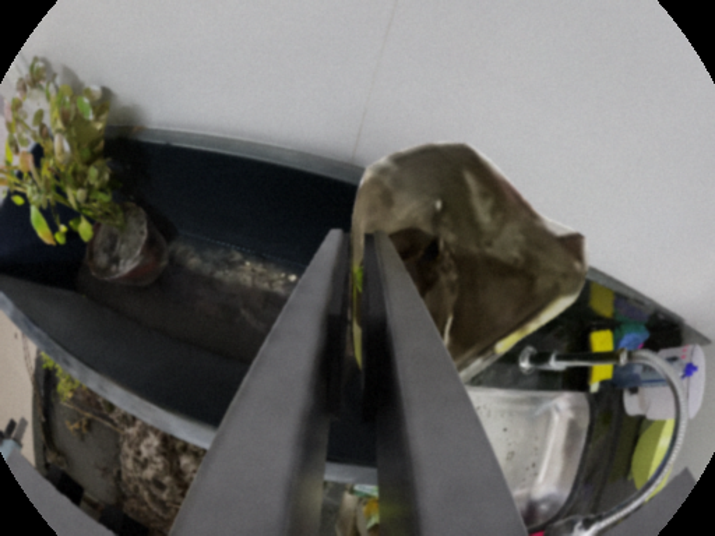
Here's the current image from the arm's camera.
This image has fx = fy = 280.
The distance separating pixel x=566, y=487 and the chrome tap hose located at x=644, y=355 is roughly 0.493 meters.
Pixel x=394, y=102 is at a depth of 0.149 meters.
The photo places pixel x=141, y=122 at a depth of 0.187 meters.
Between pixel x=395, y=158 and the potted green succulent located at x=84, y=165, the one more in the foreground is pixel x=395, y=158.
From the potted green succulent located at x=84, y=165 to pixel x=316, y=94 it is 0.223 meters.
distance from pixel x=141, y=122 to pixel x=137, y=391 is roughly 0.243 meters
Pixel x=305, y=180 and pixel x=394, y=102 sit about 0.096 meters from each other.
